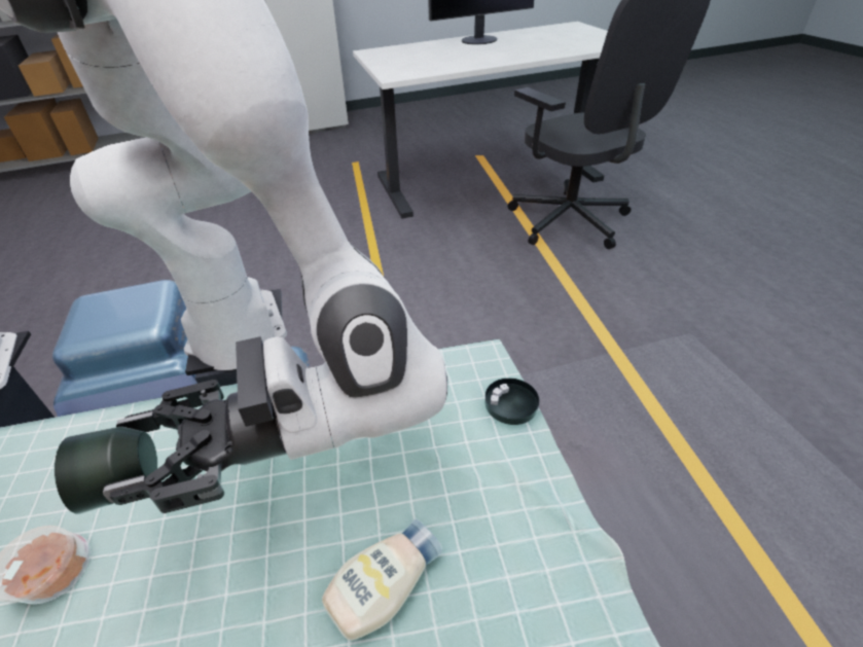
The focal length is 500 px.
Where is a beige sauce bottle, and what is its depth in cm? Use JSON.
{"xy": [374, 579], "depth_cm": 55.5}
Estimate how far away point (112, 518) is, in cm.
67.5
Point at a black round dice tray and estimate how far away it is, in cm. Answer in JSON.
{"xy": [519, 406], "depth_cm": 77.1}
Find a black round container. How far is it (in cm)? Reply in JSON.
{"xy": [122, 454], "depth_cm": 47.2}
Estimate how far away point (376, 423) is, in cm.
49.8
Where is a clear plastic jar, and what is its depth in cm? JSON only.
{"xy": [72, 577], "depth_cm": 60.2}
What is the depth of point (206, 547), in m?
0.636
